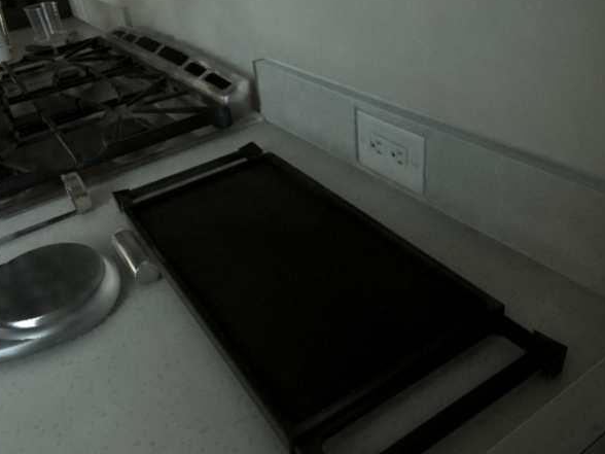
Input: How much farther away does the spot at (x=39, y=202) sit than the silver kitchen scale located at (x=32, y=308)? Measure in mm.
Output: 247 mm
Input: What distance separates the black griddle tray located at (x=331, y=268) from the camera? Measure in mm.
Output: 533 mm
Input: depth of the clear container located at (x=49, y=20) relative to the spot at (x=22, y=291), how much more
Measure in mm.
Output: 1081 mm
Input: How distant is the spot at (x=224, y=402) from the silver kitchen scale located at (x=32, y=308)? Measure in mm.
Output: 221 mm
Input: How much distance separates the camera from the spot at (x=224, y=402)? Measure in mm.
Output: 441 mm
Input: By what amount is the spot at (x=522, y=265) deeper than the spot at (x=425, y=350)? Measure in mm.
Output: 121 mm
